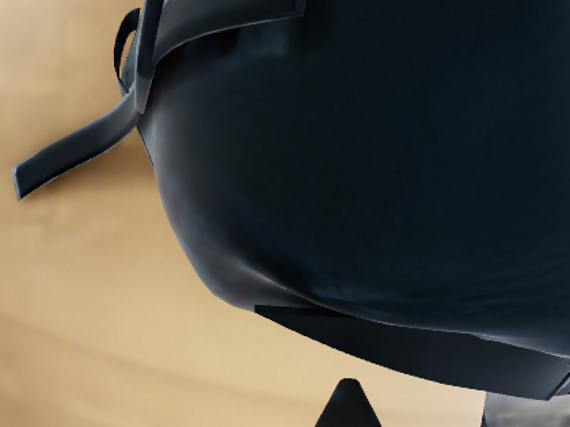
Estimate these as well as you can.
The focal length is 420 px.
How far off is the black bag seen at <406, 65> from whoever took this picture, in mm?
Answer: Measured from the camera, the black bag seen at <406, 65> is 58 millimetres away.
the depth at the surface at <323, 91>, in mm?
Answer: From where the picture was taken, the surface at <323, 91> is about 68 millimetres away.
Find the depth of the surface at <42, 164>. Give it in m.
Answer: In camera coordinates, the surface at <42, 164> has a depth of 0.246 metres.
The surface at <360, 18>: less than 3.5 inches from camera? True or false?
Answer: true
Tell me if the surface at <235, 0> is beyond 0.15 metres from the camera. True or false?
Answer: false
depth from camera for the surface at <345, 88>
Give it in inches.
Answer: Measured from the camera, the surface at <345, 88> is 2.6 inches away.
